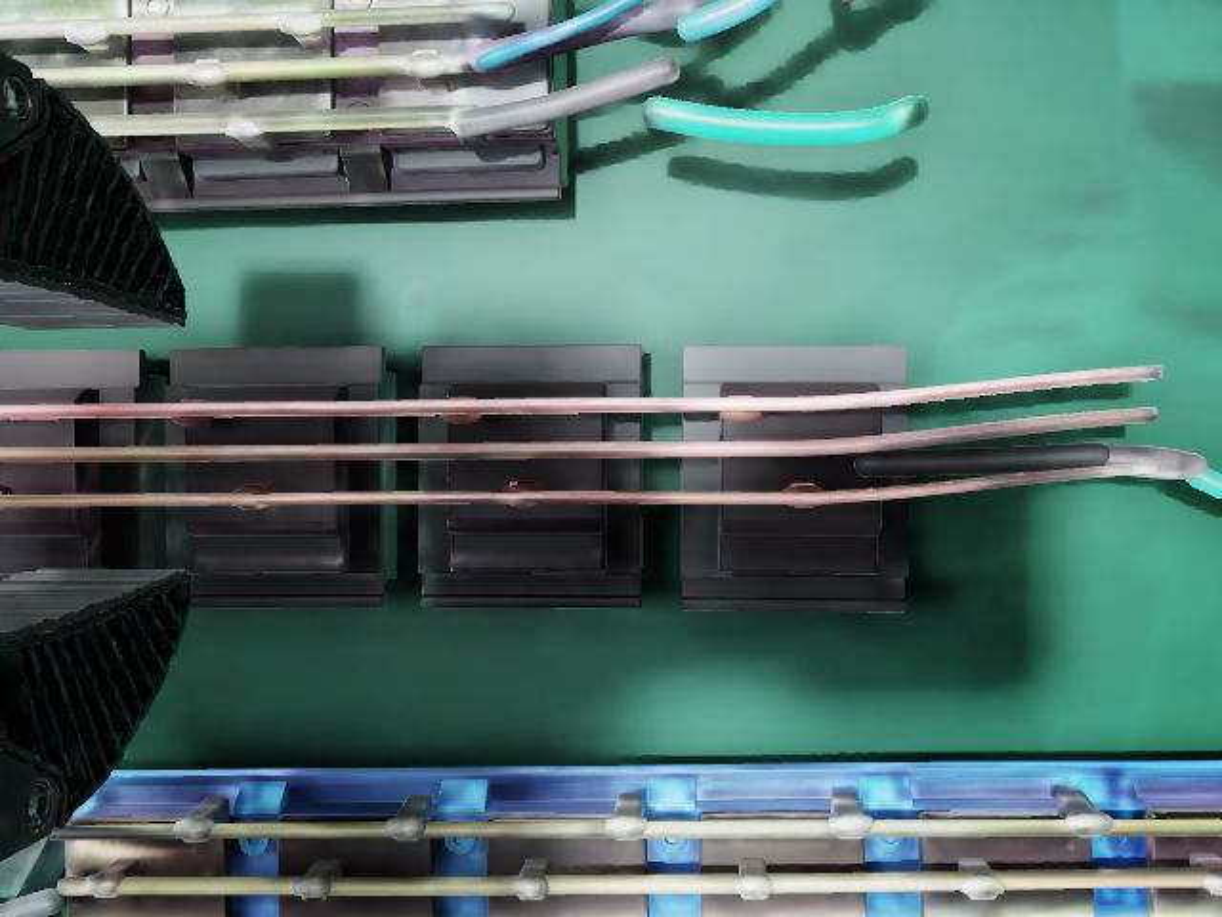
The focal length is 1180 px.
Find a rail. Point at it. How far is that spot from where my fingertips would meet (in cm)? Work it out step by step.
Where the fingertips would meet: at (112, 448), depth ≈ 18.7 cm
Rail: at (270, 503), depth ≈ 22.4 cm
Ahead = object depth - fingertip depth = 22.4 - 18.7 = 3.7 cm
Right of the fingertips ≈ 1.4 cm
Down from the fingertips ≈ 1.0 cm
Straight-line distance = √(ahead² + right² + down²) = √(3.7² + 1.4² + 1.0²) = 4.1 cm
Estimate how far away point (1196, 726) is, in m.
0.248
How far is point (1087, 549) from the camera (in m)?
0.248
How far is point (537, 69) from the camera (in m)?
0.228
